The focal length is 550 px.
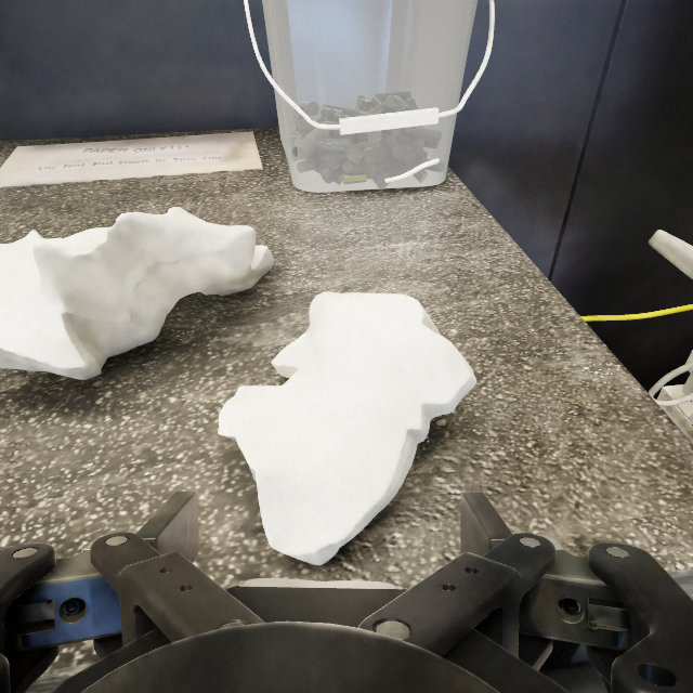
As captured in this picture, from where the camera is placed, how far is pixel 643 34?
699 mm

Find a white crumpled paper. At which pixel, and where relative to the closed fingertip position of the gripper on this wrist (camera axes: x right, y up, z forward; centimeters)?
(343, 373), offset (0.5, 4.5, 3.4)

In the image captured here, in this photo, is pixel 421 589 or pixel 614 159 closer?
pixel 421 589

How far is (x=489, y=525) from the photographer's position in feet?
0.49

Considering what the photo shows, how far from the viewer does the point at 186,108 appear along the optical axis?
665 millimetres

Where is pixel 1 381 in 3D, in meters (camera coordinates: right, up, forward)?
(-0.199, -0.020, 0.316)

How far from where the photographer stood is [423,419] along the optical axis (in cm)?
23.2

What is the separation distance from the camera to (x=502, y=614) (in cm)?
10.9

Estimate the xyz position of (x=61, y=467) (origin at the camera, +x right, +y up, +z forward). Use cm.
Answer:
(-13.9, -5.9, 26.7)

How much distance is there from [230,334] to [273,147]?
0.36 meters

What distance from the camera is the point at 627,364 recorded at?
107.4cm

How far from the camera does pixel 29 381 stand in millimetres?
316

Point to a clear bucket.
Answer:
(371, 77)

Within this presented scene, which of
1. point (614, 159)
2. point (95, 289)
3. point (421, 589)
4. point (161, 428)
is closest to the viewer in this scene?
point (421, 589)

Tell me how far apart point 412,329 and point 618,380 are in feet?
0.53

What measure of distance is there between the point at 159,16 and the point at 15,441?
0.52m

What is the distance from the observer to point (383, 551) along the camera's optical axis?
231 mm

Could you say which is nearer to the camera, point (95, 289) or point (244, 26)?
point (95, 289)

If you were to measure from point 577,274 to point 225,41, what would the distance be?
2.105 feet

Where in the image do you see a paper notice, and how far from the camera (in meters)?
(212, 158), 0.599 meters
